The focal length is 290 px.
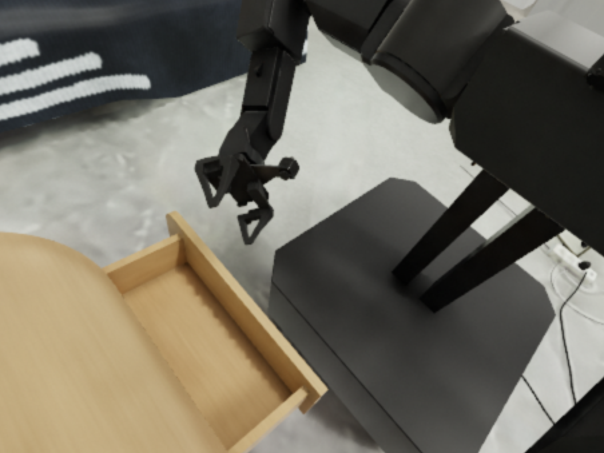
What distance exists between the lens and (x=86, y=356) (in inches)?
13.70

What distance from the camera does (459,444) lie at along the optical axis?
20.08 inches

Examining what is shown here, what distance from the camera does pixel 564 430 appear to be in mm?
244

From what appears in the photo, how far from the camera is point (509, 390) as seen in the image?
588 mm

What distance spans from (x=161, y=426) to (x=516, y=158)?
19.57 inches

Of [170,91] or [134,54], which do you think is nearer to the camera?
[134,54]

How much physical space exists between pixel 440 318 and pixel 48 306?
0.746 meters

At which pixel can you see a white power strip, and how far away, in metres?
(573, 265), 1.139 metres

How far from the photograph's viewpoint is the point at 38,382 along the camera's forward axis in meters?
0.324

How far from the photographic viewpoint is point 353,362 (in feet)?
1.901

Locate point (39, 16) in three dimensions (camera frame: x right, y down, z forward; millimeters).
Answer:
(-761, -592, 943)

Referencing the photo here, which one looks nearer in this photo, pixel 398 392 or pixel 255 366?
pixel 255 366

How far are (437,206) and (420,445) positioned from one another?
26.11 inches

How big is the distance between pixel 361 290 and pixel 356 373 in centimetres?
19.5

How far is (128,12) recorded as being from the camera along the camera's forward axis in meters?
1.075

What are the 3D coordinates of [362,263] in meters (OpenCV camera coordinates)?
(0.160, 0.108, 0.737)

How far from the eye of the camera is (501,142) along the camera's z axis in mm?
315

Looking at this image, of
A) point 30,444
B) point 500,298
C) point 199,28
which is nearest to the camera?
point 30,444
